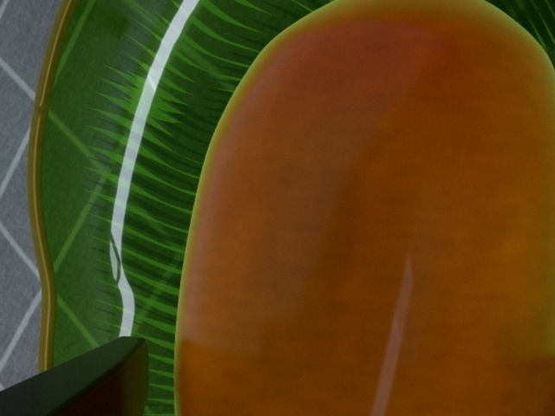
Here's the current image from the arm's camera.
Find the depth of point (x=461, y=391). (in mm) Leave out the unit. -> 79
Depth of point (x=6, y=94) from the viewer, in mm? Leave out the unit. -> 222
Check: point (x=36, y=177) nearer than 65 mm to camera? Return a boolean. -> False
